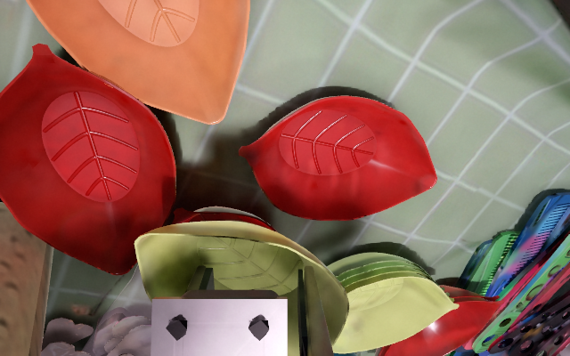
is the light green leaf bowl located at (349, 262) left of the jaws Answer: No.
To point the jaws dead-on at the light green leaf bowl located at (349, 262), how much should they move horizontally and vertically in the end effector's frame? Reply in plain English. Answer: The in-plane displacement from the gripper axis to the light green leaf bowl located at (349, 262) amounts to 55 mm to the right and 33 mm down.
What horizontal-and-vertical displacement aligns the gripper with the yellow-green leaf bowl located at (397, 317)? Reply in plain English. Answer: The offset is 94 mm to the right and 86 mm down.
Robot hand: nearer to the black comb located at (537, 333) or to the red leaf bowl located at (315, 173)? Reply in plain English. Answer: Go with the red leaf bowl.
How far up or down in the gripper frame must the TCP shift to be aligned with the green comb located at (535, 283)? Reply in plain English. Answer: In gripper coordinates, the vertical correction needed to align with the green comb located at (535, 283) is 80 mm down.
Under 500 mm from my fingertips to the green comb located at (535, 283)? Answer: Yes.
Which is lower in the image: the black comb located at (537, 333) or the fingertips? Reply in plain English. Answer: The black comb located at (537, 333) is lower in the image.
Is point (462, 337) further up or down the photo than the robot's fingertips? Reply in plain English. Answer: Point (462, 337) is further down in the photo.
